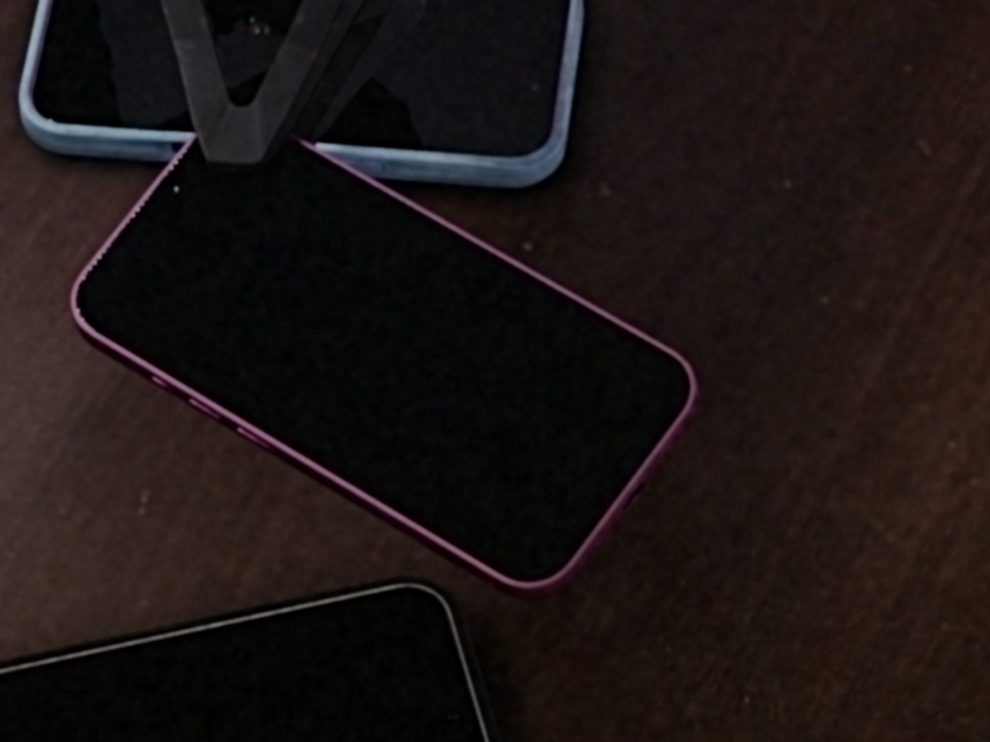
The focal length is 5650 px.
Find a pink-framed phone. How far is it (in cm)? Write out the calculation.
Position in the image: (356, 314)
Edges: (309, 477), (458, 228)
Size in the image = √((458 − 309)² + (477 − 228)²) = 290 px
Real size ≈ 7.3 cm
Depth = focal length × real size / size in the image = 5650 × 7.3 / 290 = 142.2 cm
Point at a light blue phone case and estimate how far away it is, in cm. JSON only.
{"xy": [517, 168], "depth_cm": 154.0}
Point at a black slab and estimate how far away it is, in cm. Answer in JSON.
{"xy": [297, 601], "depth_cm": 144.9}
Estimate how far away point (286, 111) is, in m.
1.383
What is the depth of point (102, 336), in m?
1.365
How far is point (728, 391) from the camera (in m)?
1.503
